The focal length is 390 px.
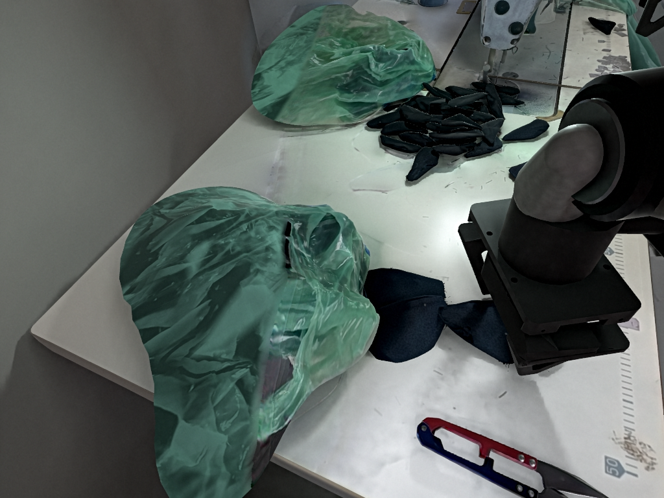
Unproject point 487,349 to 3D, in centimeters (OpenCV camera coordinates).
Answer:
(12.6, 8.2, 31.4)

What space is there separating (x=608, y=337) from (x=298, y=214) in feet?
0.820

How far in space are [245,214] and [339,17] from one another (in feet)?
1.434

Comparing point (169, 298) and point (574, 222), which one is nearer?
point (574, 222)

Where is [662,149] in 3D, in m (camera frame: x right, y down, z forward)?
(0.111, -0.033, 0.130)

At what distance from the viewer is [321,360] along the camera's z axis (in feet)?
0.909

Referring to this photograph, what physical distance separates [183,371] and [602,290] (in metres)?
0.267

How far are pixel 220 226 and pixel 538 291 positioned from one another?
248 millimetres

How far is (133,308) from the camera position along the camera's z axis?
0.315m

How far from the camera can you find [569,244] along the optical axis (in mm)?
206

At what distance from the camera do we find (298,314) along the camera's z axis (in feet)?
0.908

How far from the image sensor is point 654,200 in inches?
5.55

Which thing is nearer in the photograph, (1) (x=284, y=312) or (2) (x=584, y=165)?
(2) (x=584, y=165)

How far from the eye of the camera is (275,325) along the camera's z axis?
0.893 feet

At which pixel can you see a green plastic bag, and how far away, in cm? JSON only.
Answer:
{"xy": [340, 42], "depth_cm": 59.9}

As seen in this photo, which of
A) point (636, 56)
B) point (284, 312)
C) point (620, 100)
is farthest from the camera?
point (636, 56)

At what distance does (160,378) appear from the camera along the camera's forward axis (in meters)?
0.268

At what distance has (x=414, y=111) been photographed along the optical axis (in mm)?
536
